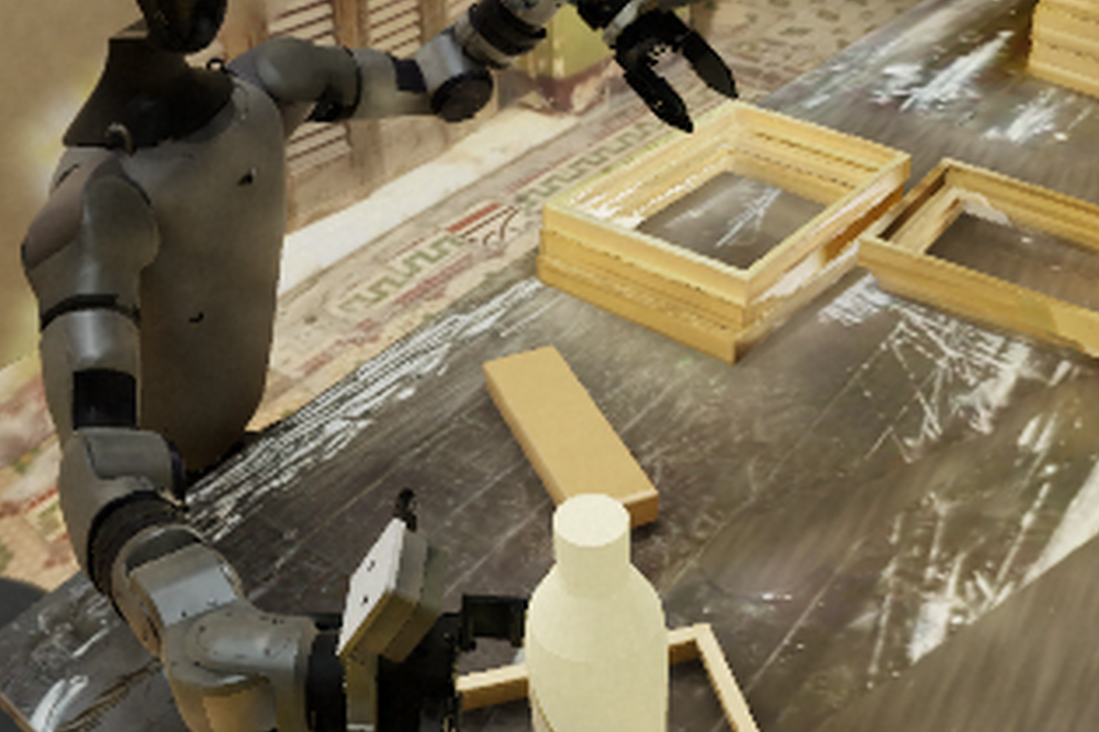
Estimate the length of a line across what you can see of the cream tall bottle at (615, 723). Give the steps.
Real size ≈ 6.0 cm
Edges: (532, 723), (664, 723)
Apparent size = 664 - 532 = 132 px
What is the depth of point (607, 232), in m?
0.989
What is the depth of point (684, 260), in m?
0.952
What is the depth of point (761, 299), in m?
0.962
